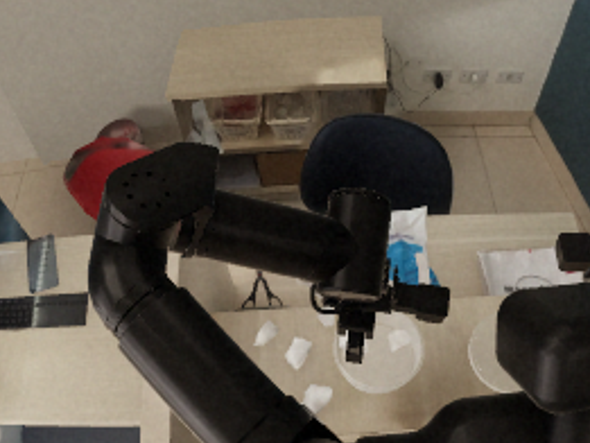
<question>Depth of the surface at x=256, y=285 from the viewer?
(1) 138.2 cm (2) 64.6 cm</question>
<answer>1</answer>
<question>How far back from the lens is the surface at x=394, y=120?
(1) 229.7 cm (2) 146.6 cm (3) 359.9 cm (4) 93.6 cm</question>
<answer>2</answer>
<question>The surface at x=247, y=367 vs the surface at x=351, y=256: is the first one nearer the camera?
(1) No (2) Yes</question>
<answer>2</answer>
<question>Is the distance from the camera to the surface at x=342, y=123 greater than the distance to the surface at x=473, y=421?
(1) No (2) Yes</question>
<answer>2</answer>
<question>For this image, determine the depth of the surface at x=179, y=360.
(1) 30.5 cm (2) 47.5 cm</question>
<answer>2</answer>
